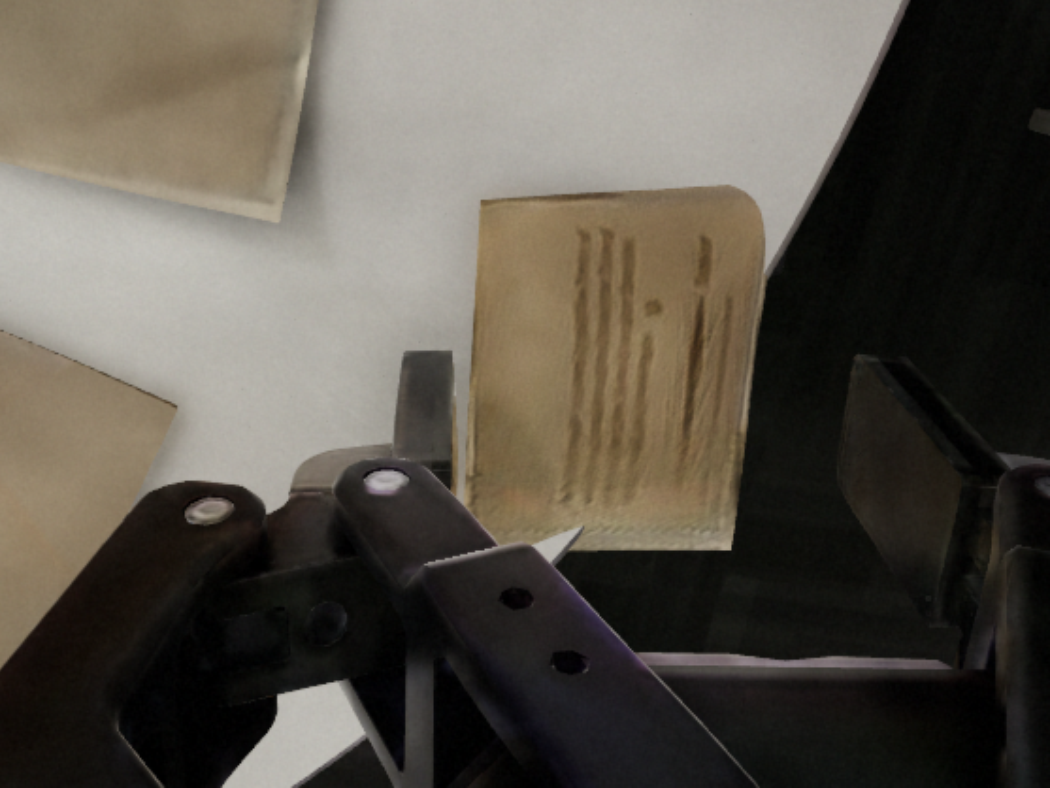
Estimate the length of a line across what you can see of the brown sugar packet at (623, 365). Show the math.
Physical span ≈ 4.7 cm
Endpoints: (471, 357), (752, 373)
Span in the image = √((752 − 471)² + (373 − 357)²) = 281 px
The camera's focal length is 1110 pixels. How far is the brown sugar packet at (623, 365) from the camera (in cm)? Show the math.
Depth = focal length × physical span / span in the image = 1110 × 4.7 / 281 = 18.6 cm
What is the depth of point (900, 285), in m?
0.950
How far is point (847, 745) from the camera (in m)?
0.087
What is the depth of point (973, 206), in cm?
92.4
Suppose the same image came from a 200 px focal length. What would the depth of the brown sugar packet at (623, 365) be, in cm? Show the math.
Depth = focal length × physical span / span in the image = 200 × 4.7 / 281 = 3.3 cm
